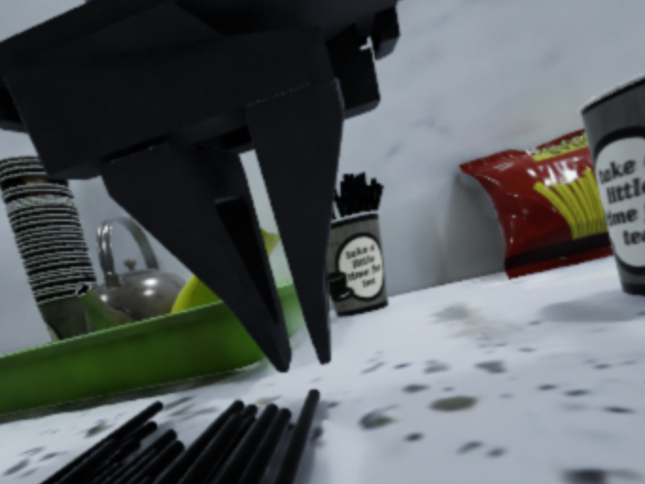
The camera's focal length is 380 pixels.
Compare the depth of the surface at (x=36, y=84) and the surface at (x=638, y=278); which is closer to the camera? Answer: The surface at (x=36, y=84)
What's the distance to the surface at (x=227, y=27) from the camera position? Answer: Approximately 10.3 cm
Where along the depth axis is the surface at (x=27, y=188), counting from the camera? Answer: Approximately 41.1 cm
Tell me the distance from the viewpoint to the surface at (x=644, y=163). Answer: Approximately 17.7 cm
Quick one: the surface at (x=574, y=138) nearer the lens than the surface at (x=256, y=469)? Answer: No
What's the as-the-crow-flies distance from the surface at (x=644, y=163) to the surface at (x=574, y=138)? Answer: Approximately 27.9 cm
